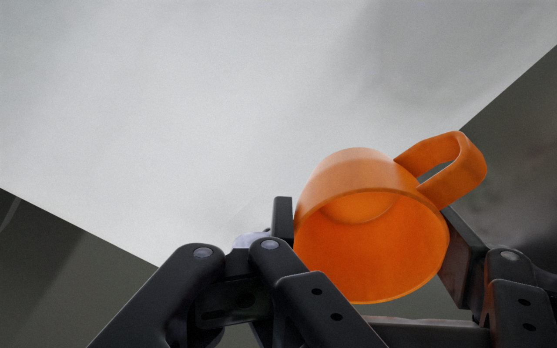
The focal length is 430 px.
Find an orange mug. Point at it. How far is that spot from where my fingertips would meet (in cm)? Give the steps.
Where the fingertips would meet: pixel (358, 218), depth: about 17.2 cm
Orange mug: pixel (341, 229), depth: about 18.8 cm
Ahead = object depth - fingertip depth = 18.8 - 17.2 = 1.6 cm
Right of the fingertips: about -0.4 cm
Down from the fingertips: about 0.7 cm
Total distance = sqrt(ahead^2 + right^2 + down^2) = sqrt(1.6^2 + (-0.4)^2 + 0.7^2) = 1.8 cm
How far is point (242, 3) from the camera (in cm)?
23.4
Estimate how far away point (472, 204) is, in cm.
123.5
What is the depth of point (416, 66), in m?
0.25
